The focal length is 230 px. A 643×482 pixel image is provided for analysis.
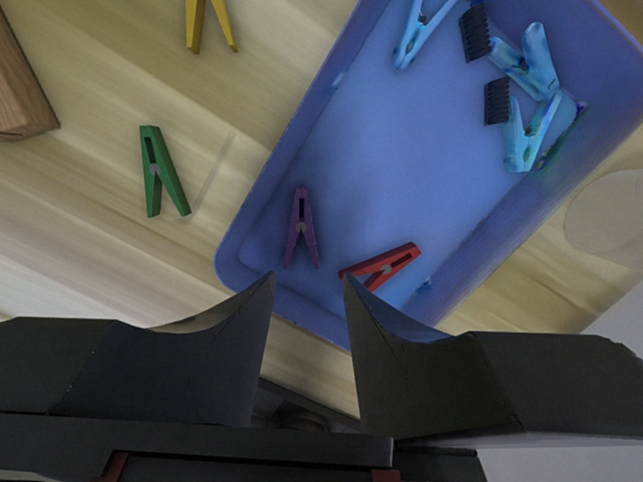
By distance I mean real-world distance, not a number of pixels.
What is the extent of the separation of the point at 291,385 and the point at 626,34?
0.371 m

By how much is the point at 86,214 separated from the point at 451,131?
12.30 inches

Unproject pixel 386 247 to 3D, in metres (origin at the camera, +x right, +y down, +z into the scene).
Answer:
(0.056, 0.005, 0.214)

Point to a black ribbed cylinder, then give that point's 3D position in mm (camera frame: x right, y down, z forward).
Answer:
(477, 49), at (101, -126, 155)

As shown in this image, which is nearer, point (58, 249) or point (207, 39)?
point (207, 39)

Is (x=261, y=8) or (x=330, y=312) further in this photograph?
(x=330, y=312)

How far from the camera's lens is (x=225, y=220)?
0.199 meters

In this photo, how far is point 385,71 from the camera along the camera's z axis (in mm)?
165

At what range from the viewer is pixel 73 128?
0.543ft

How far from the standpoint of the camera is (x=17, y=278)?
20.7 centimetres

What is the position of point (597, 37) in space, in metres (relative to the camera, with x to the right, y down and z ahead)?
(0.161, -0.120, 0.145)

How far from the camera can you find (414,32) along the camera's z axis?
15.0 cm

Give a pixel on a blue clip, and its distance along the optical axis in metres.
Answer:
(538, 73), 0.155 metres

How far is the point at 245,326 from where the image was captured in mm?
93

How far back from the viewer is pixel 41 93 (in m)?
0.153

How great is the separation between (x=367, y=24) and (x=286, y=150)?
0.094 meters

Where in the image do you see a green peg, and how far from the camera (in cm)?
[165, 174], 17.1 cm

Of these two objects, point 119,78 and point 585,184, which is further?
point 585,184

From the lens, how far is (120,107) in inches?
6.42

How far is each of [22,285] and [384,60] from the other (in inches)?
15.06
